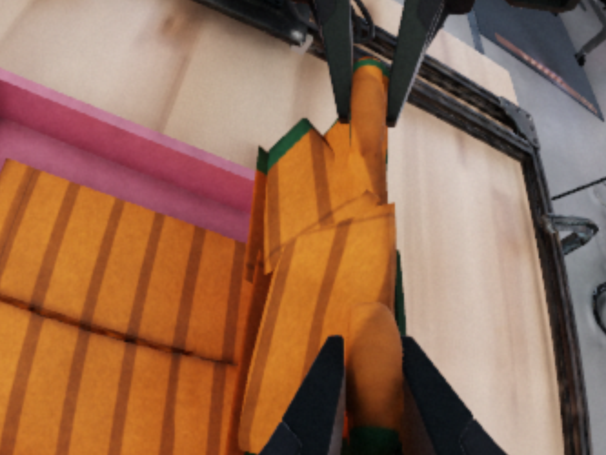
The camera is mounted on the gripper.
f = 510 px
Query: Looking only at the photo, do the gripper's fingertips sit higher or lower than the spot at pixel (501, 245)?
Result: Lower.
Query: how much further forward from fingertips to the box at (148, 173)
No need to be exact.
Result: Approximately 18 cm.
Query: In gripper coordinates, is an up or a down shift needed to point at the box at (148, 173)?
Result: Down.
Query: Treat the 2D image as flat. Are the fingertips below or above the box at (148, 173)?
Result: Below.
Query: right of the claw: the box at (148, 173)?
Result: No.
